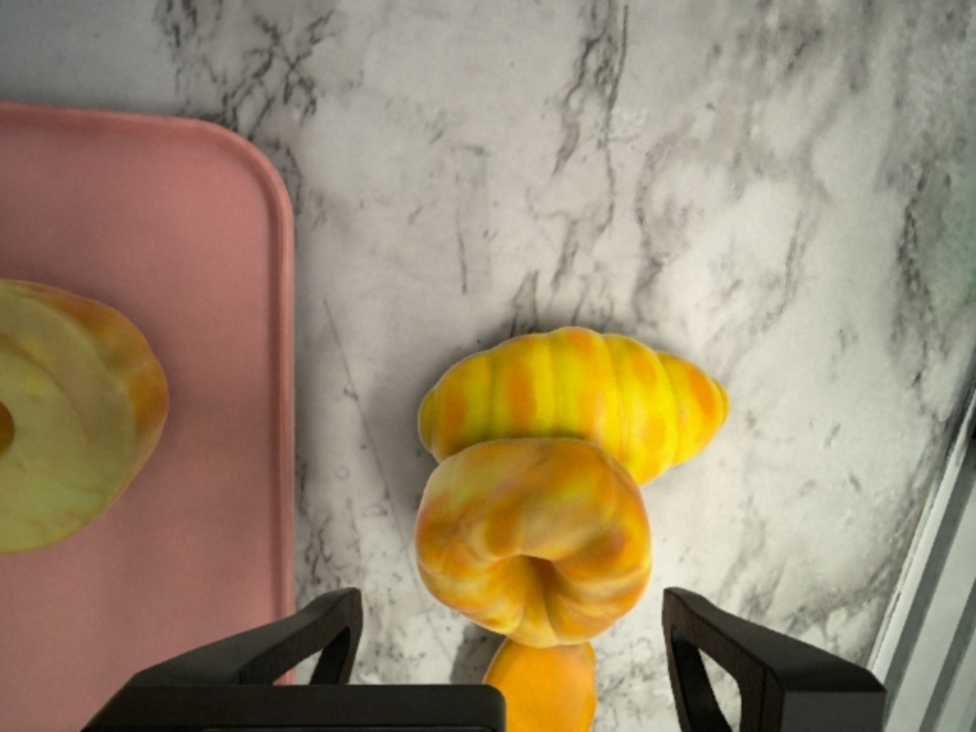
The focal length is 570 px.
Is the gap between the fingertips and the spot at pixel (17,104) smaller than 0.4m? Yep
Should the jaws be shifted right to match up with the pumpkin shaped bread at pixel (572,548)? Yep
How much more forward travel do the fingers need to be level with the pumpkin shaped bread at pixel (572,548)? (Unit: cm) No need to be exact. Still 2cm.
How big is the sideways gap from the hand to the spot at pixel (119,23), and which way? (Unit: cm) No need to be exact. Best guess: 14cm to the left.
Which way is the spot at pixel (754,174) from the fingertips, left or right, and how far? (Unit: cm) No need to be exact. Approximately 10cm to the right.
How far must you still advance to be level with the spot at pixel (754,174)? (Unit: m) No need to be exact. 0.10m forward.
